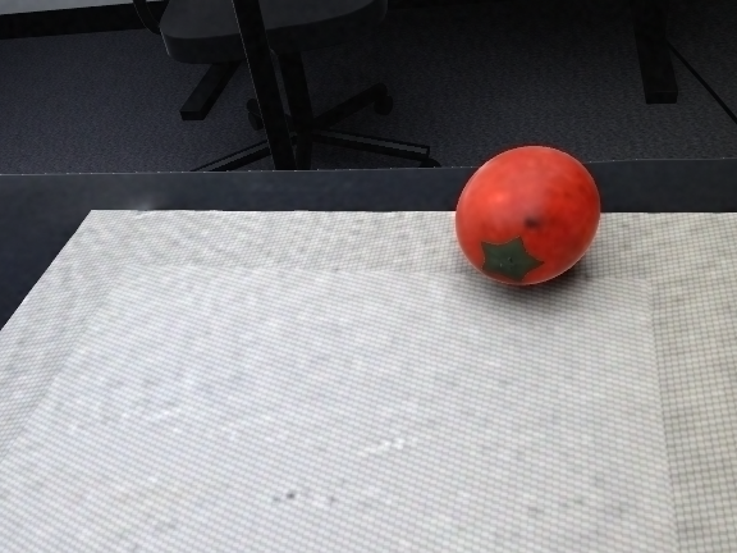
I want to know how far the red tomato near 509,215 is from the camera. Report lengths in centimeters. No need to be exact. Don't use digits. Twenty-six centimetres.
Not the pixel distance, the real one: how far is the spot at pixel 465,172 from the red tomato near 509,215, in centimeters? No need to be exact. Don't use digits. Eleven centimetres.
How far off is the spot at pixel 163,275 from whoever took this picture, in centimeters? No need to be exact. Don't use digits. Thirty-three centimetres.
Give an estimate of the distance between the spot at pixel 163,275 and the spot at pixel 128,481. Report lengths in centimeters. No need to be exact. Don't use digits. Eleven centimetres.
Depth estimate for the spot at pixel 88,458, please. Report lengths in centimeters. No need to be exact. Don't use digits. Twenty-six centimetres.
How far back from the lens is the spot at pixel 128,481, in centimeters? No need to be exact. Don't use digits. Twenty-five centimetres.
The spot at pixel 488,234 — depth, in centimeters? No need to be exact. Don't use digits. Twenty-seven centimetres.
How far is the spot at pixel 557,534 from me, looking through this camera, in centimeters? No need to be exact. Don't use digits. Twenty-two centimetres.
